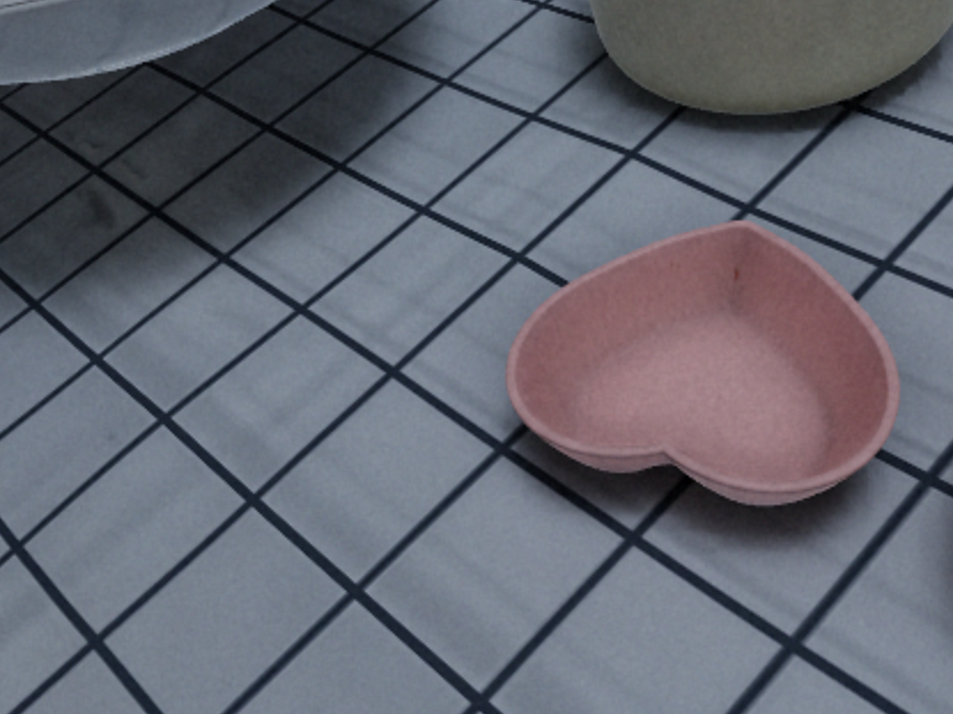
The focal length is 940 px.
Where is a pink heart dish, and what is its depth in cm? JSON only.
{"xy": [611, 347], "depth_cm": 21.5}
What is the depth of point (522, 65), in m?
0.295
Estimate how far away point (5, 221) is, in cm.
30.7
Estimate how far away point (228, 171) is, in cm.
29.7
